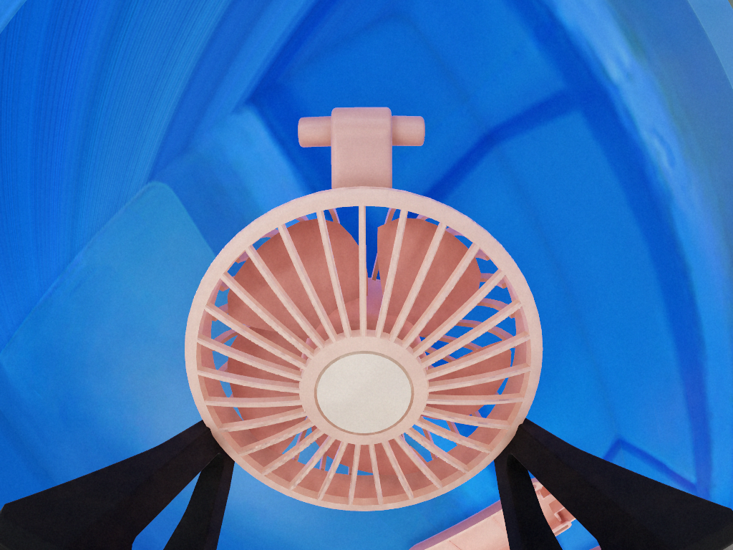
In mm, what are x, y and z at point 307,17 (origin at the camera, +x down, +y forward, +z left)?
(-70, 86, 16)

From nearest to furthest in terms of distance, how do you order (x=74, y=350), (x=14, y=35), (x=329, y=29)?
(x=14, y=35)
(x=329, y=29)
(x=74, y=350)

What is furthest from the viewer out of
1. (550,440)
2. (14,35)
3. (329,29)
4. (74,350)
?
(74,350)

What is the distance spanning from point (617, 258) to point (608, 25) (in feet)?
0.207

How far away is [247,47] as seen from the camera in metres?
0.084

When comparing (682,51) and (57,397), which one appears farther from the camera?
(57,397)

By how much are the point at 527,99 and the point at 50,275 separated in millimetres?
183

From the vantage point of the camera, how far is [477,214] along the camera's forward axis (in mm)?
122

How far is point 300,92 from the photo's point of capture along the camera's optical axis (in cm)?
11.4

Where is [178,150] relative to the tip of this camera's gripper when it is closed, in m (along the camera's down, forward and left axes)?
(-0.089, 0.006, 0.064)

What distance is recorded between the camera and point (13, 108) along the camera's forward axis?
0.148 feet

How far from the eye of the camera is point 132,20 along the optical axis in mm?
50

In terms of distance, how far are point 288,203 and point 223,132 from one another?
0.061 meters

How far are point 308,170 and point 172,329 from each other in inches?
3.11

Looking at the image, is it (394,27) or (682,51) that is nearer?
(682,51)

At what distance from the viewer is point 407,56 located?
111mm

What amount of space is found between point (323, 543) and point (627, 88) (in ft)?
0.684

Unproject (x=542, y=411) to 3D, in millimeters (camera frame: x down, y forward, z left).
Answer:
(56, 139, -73)

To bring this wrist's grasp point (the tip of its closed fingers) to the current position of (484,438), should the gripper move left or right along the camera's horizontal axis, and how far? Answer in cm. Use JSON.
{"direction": "right", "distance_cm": 3.5}

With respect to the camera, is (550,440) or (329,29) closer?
(550,440)

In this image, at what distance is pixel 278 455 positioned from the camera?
0.347 feet

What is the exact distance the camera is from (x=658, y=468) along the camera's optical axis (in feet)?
0.379

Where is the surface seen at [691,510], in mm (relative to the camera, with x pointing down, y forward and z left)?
(39, 38, -54)

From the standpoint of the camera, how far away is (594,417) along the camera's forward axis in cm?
14.0

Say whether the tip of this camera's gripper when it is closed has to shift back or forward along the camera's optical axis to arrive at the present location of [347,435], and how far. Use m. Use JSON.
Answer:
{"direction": "back", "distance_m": 0.025}

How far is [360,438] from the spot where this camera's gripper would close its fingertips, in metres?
0.026
